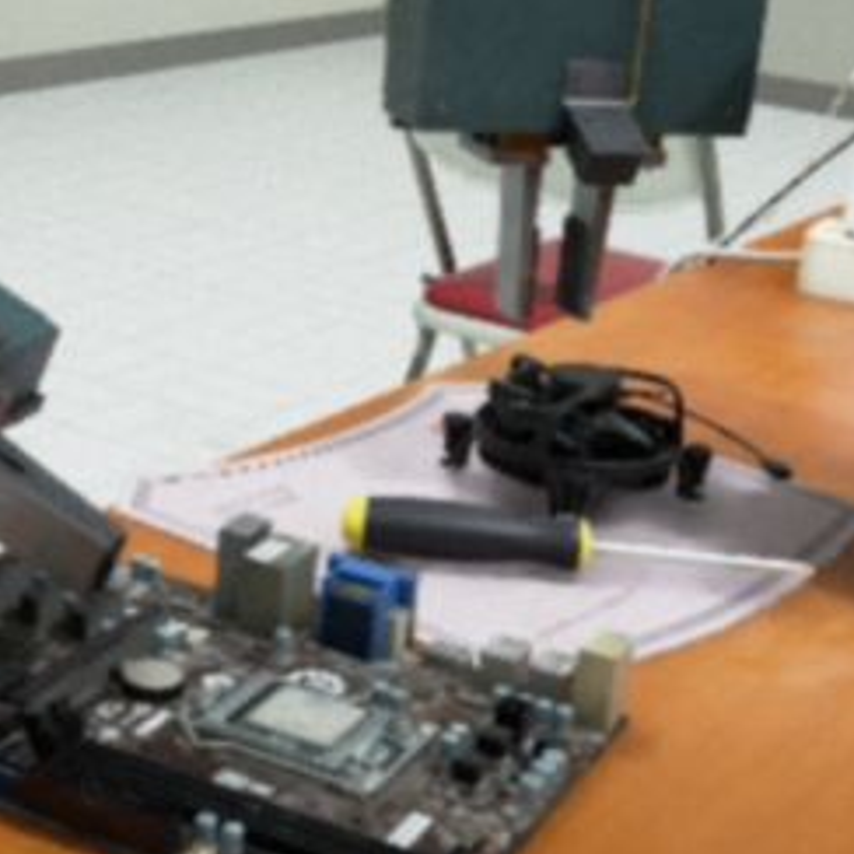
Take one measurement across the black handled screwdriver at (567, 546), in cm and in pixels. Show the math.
Real size ≈ 17.6 cm
Edges: (339, 518), (779, 573)
Apparent size = √((779 − 339)² + (573 − 518)²) = 443 px
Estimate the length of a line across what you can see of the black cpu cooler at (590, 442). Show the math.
Real size ≈ 11.7 cm
Edges: (441, 421), (709, 459)
Apparent size = √((709 − 441)² + (459 − 421)²) = 271 px
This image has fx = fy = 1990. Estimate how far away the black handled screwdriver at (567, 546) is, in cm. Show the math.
Distance = focal length × real size / apparent size = 1990 × 17.6 / 443 = 79.1 cm
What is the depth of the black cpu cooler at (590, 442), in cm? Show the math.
Distance = focal length × real size / apparent size = 1990 × 11.7 / 271 = 85.9 cm
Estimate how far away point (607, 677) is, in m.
0.658
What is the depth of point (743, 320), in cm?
118.3
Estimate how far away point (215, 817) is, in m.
0.577
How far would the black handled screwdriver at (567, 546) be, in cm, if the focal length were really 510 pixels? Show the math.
Distance = focal length × real size / apparent size = 510 × 17.6 / 443 = 20.3 cm
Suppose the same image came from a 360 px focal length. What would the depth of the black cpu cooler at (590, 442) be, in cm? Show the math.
Distance = focal length × real size / apparent size = 360 × 11.7 / 271 = 15.5 cm
